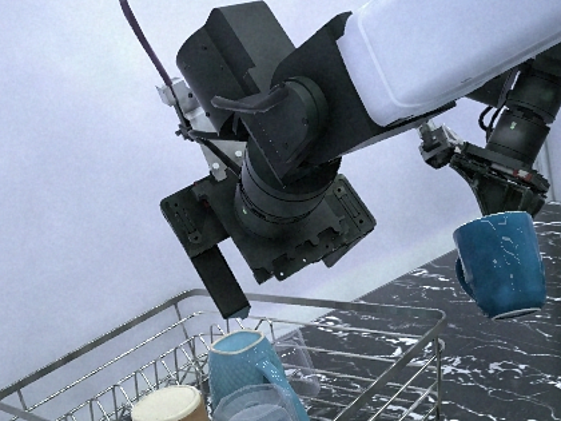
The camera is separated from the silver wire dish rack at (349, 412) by 529 mm.
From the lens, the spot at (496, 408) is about 689 mm away.
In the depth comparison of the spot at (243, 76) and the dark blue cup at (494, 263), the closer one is the spot at (243, 76).
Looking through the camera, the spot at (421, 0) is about 279 mm away.
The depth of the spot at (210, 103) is 411 mm.
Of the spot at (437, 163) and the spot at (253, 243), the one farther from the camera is the spot at (437, 163).
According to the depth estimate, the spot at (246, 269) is 1008 mm from the camera.
